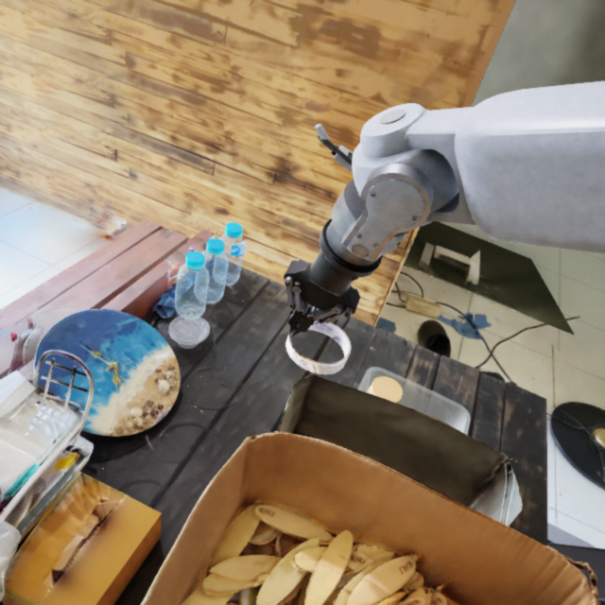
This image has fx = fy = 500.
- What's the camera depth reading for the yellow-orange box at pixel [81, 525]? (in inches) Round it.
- About 21 inches
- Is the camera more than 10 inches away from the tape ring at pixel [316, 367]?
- Yes
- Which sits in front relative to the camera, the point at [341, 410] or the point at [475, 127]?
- The point at [475, 127]
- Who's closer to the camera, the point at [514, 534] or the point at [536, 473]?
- The point at [514, 534]
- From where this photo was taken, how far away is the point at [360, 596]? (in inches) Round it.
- About 21 inches
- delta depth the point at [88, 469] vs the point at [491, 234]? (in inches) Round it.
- About 10 inches
